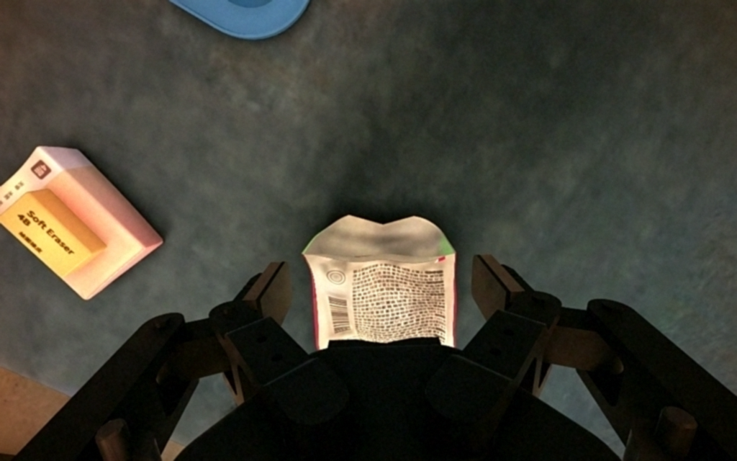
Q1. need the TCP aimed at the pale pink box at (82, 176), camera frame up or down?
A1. up

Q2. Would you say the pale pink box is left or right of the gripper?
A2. left

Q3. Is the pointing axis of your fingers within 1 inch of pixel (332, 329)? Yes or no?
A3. no

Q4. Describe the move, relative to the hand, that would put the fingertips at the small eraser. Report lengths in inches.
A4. left: 6.5, up: 0.3, forward: 0.6

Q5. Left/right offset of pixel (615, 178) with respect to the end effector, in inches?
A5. right: 5.9

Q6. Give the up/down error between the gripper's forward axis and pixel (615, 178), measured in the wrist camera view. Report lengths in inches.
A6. up: 1.4

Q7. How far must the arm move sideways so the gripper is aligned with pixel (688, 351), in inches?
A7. right: 9.2

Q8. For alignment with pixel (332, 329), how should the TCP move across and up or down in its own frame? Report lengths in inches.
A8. left: 1.1, down: 1.9

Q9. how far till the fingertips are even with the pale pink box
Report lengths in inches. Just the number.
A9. 1.4

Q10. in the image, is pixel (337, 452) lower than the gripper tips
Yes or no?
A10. yes

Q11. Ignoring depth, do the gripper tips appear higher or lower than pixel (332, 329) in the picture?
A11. higher

